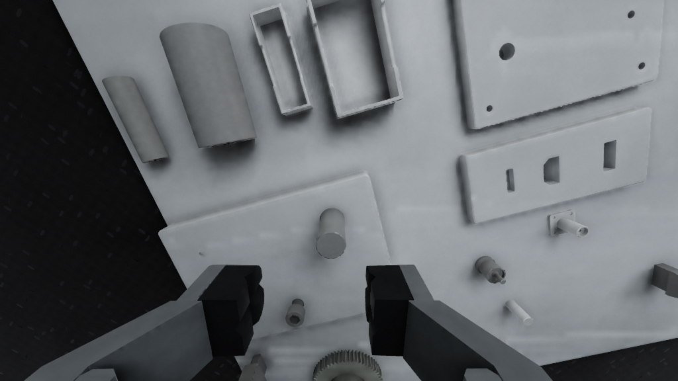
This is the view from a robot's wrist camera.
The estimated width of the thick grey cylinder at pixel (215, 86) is three centimetres.
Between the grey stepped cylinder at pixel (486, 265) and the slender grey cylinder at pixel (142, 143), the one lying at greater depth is the grey stepped cylinder.
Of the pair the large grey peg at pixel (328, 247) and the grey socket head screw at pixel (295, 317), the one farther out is the grey socket head screw.
